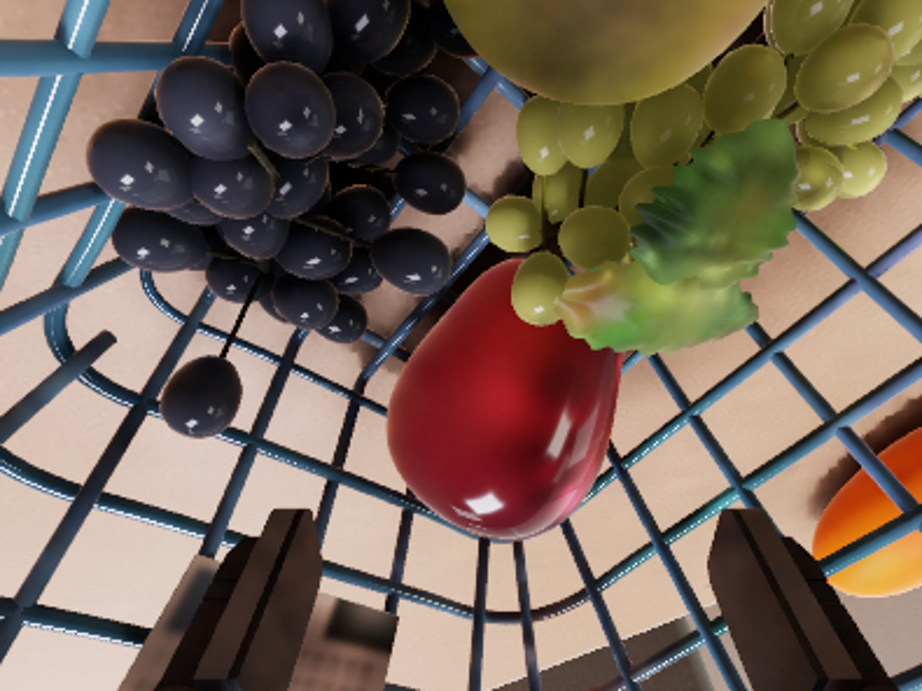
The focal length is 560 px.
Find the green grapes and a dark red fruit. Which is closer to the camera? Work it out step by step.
Green grapes: pixel (678, 281), depth ~ 12.7 cm
Dark red fruit: pixel (510, 447), depth ~ 14.8 cm
Comparison: 12.7 < 14.8
Closer to the camera: green grapes
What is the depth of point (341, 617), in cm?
15.1
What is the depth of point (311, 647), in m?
0.143
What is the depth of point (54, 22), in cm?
13.2
